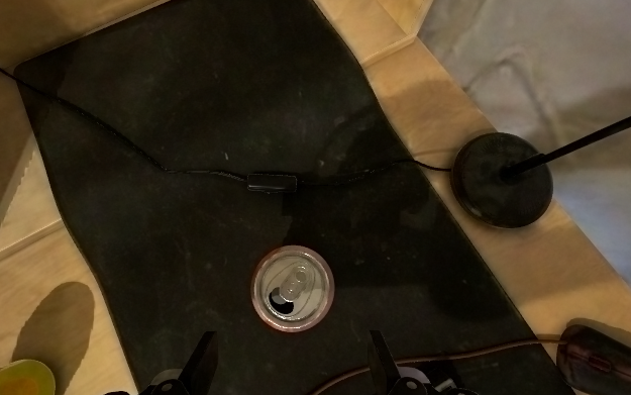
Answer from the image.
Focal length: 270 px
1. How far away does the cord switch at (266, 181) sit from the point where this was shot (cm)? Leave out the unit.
31.7
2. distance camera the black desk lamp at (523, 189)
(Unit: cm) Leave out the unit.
33.6
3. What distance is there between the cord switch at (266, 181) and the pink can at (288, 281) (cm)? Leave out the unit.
14.9
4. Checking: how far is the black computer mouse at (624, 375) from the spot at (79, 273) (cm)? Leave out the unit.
58.1
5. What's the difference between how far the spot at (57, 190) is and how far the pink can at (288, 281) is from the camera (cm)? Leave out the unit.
10.1
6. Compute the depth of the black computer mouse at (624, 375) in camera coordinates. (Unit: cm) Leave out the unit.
27.9
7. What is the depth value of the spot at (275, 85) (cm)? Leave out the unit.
34.9
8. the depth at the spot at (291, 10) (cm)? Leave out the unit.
38.6
